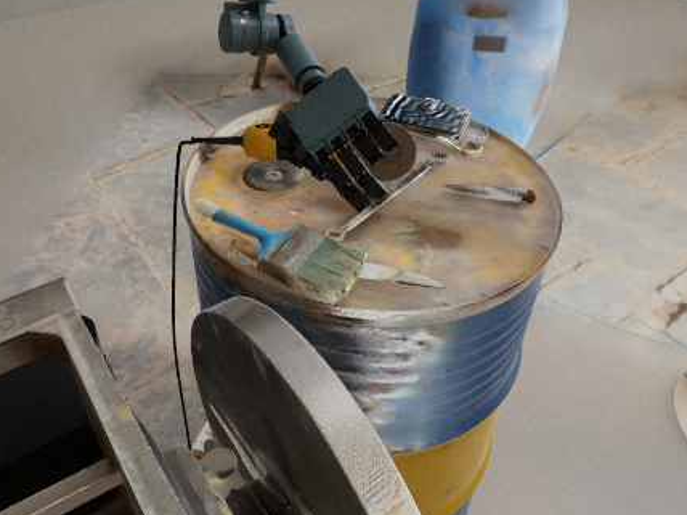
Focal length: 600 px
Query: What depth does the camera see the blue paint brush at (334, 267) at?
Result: 0.812 metres
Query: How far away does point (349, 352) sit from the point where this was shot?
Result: 0.834 metres
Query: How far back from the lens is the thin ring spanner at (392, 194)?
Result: 0.990 metres
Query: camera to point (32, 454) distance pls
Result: 0.712 metres
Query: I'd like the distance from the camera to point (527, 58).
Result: 2.195 metres
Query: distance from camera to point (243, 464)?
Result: 0.788 metres
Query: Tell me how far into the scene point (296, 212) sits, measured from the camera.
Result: 0.946 metres
